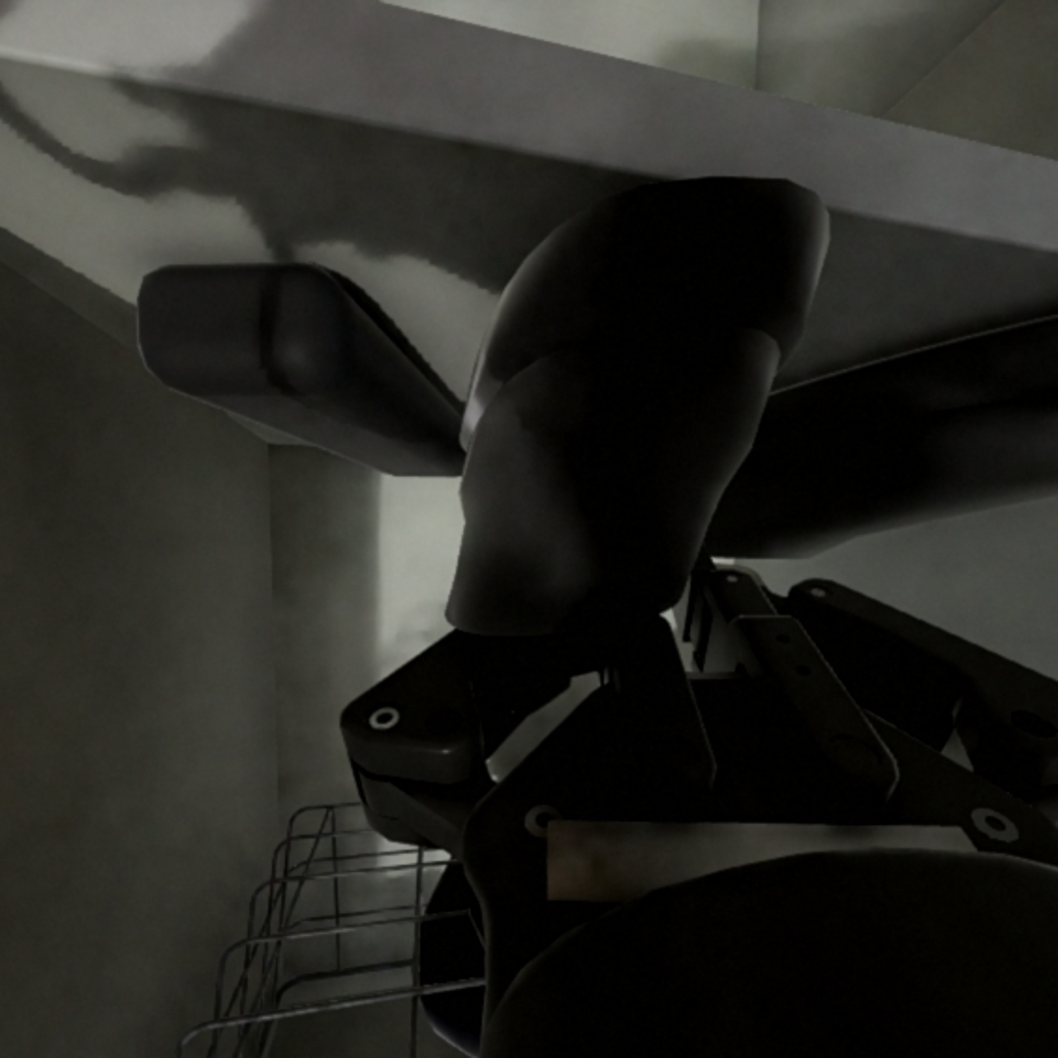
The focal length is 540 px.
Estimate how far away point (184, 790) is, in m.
0.231
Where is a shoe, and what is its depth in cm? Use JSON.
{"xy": [672, 351], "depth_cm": 7.2}
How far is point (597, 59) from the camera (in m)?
0.094
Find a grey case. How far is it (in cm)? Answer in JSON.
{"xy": [237, 361], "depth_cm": 12.6}
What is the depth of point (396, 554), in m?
0.381
